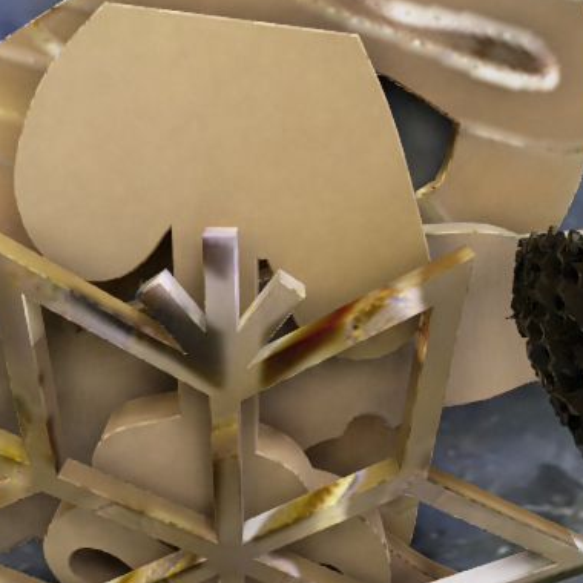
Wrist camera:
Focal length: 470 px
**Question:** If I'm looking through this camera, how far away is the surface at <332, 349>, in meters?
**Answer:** 0.087 m

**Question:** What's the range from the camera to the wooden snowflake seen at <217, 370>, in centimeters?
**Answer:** 8.8 cm

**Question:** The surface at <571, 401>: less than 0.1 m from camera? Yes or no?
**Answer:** yes

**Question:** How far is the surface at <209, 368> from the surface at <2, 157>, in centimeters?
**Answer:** 5.8 cm

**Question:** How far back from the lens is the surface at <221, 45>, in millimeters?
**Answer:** 67 mm

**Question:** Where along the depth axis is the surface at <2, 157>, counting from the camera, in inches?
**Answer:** 3.5 in

